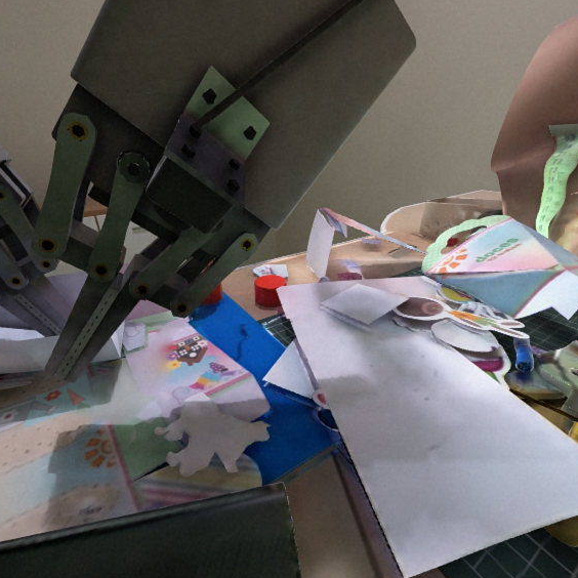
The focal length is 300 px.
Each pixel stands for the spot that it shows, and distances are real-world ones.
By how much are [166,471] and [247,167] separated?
0.147 m

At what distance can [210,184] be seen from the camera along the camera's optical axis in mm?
88

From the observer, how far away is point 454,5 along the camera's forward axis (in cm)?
134.0

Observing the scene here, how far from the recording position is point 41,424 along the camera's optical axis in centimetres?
16.2

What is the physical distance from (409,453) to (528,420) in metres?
0.059

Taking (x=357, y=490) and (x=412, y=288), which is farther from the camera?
(x=412, y=288)

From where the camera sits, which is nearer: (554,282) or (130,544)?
(130,544)

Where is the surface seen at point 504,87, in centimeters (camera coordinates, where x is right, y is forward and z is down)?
(82.6, 128.4, -78.4)

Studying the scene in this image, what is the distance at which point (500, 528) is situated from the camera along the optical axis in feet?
0.380

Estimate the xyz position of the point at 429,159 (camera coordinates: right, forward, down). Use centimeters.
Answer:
(67.6, 158.2, -63.6)

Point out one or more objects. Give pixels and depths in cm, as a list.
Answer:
- small white paper square (363, 305): 25.3 cm
- pastel paper gift box (550, 276): 22.9 cm
- red glue cap (264, 295): 29.7 cm

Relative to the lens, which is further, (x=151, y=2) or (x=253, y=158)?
(x=253, y=158)

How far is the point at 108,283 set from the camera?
0.419 ft

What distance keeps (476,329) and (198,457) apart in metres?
0.196

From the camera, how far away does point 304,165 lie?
132 mm

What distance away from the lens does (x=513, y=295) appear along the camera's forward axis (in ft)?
0.806

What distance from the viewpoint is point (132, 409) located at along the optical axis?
177 mm

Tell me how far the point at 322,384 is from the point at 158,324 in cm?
15.8
